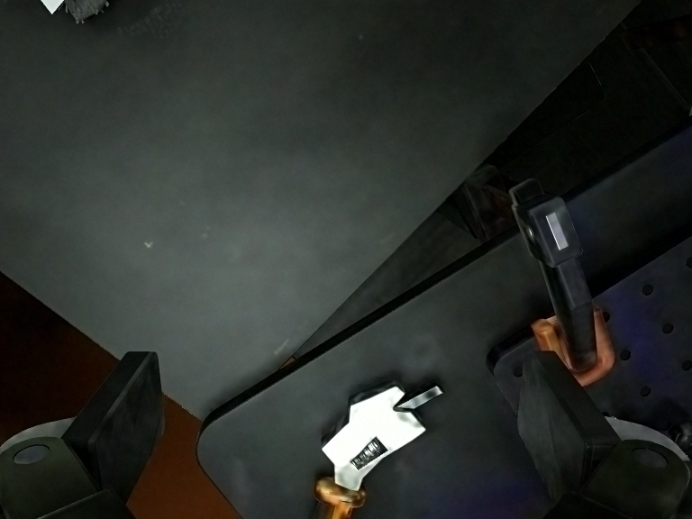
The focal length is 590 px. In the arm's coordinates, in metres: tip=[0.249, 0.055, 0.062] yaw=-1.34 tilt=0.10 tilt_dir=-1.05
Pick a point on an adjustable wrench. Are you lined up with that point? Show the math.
Adjustable wrench: at (393, 429)
Spot straight below the gripper: (315, 234)
Gap right in the image ≈ 0.038 m
Gap up in the image ≈ -0.098 m
Image right, in the arm's axes = (cos(yaw), sin(yaw)) = (cos(-1.34), sin(-1.34)) = (0.229, -0.973)
Image up, in the arm's axes = (-sin(yaw), cos(yaw)) = (0.973, 0.229)
Move = gap right · image right + gap up · image up = 0.038 · (0.229, -0.973) + (-0.098) · (0.973, 0.229) = (-0.087, -0.059) m
New position = tip + move = (0.249, 0.055) + (-0.087, -0.059) = (0.162, -0.004) m
Distance to move = √((-0.087)² + (-0.059)²) = 0.105 m
Lined up (within 0.02 m)? 0.105 ≥ 0.02, so no
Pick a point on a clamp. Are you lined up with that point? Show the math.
Clamp: at (573, 298)
Spot straight below the gripper: (315, 234)
Gap right in the image ≈ 0.111 m
Gap up in the image ≈ -0.019 m
Image right, in the arm's axes = (cos(yaw), sin(yaw)) = (cos(-1.34), sin(-1.34)) = (0.229, -0.973)
Image up, in the arm's axes = (-sin(yaw), cos(yaw)) = (0.973, 0.229)
Move = gap right · image right + gap up · image up = 0.111 · (0.229, -0.973) + (-0.019) · (0.973, 0.229) = (0.007, -0.112) m
New position = tip + move = (0.249, 0.055) + (0.007, -0.112) = (0.256, -0.057) m
Distance to move = √(0.007² + (-0.112)²) = 0.112 m
Lined up (within 0.02 m)? 0.112 ≥ 0.02, so no
